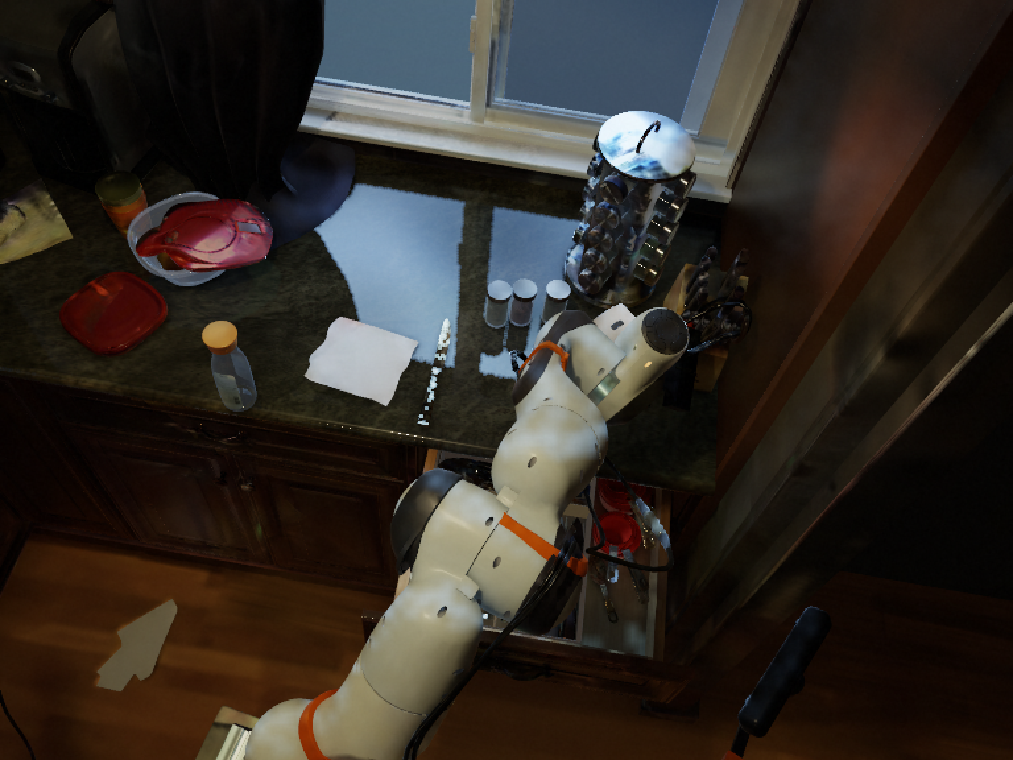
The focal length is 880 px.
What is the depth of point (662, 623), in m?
1.438
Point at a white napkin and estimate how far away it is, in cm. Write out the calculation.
Pixel: (369, 370)
Edges: (320, 345), (401, 373)
Span in pixels = √((401 − 320)² + (373 − 345)²) = 86 px
True span ≈ 15.4 cm
Depth = focal length × true span ÷ span in pixels = 880 × 15.4 ÷ 86 = 157.6 cm
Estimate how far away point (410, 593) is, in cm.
88.0
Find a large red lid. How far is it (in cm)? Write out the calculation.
Pixel: (209, 242)
Edges: (137, 242), (272, 230)
Span in pixels = √((272 − 137)² + (242 − 230)²) = 136 px
True span ≈ 23.2 cm
Depth = focal length × true span ÷ span in pixels = 880 × 23.2 ÷ 136 = 150.1 cm
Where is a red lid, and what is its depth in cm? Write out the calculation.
Pixel: (118, 317)
Edges: (77, 341), (149, 284)
Span in pixels = √((149 − 77)² + (341 − 284)²) = 92 px
True span ≈ 15.8 cm
Depth = focal length × true span ÷ span in pixels = 880 × 15.8 ÷ 92 = 151.1 cm
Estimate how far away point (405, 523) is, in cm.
92.1
